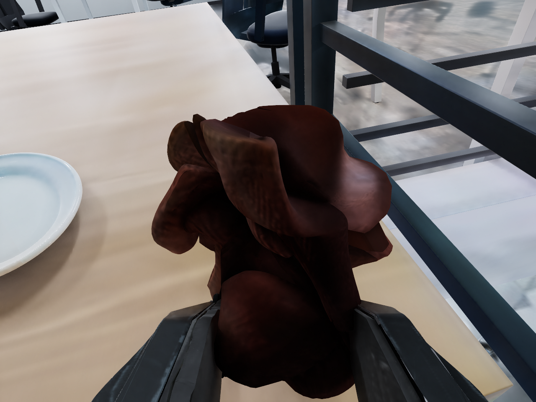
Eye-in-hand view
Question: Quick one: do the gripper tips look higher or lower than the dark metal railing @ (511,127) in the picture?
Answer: In the picture, the gripper tips appear lower than the dark metal railing @ (511,127).

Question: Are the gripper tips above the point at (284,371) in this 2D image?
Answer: Yes.

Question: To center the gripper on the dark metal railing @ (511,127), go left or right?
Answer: Should be right.

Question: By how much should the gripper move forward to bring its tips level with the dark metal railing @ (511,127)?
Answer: That'd be 5.7 in.

